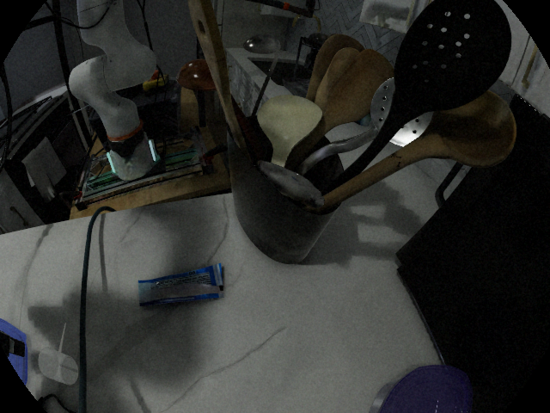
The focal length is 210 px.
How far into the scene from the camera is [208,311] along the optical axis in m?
0.246

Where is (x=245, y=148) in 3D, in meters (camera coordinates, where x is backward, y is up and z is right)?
(-0.259, 0.073, -0.037)

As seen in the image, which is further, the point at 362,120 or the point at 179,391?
the point at 362,120

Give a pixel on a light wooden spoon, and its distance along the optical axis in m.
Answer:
(480,123), 0.102 m

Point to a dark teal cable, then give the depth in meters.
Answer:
[84, 282], 0.190 meters

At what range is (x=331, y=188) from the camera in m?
0.222

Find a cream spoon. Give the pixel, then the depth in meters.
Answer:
[278, 112], 0.263 meters

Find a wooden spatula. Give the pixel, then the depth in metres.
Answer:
(205, 22), 0.112 metres

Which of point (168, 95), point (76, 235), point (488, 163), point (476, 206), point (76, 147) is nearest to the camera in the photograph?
point (488, 163)

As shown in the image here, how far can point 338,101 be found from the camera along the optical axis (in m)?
0.231

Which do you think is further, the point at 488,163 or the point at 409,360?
the point at 409,360

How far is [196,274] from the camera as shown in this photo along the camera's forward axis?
0.864 ft

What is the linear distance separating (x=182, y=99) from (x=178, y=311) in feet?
3.847

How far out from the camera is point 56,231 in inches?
10.24

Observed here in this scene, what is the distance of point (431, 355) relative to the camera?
21.6cm

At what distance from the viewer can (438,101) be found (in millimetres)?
110

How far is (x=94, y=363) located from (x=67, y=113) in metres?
1.699

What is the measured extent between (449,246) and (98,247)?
531 millimetres

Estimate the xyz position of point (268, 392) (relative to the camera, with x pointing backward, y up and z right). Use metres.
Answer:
(-0.186, -0.224, -0.008)

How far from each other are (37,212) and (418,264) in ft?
5.436

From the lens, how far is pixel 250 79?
92.1 centimetres

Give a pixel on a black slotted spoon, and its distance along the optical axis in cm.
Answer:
(464, 70), 8.2 cm
